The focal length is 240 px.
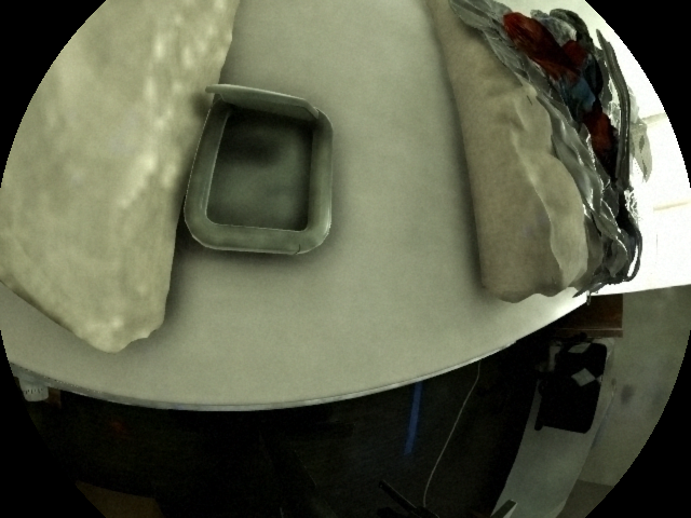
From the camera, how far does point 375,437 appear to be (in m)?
0.906

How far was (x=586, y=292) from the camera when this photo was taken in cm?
41.8

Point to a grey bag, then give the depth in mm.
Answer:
[587, 183], 89 mm

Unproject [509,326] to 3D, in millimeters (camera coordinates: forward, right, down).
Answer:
(137, 113, 47)

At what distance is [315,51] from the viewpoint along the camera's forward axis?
0.287 ft

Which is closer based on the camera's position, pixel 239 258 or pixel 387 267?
pixel 239 258

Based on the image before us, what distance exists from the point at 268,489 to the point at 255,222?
1.160 m

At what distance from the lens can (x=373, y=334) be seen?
8.4 cm

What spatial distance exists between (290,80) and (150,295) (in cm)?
9.3

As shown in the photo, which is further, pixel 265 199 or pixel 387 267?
pixel 387 267

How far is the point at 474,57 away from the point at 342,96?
0.110 metres

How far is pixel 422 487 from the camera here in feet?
3.343

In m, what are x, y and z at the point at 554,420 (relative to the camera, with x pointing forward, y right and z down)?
(0.818, 1.231, 0.951)

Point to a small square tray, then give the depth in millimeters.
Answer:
(287, 192), 71 millimeters

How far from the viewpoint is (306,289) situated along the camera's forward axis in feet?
0.244

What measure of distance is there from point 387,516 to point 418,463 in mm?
1163

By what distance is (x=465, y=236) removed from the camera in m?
0.118

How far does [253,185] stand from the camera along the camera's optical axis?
6.6cm

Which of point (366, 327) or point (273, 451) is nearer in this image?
point (366, 327)
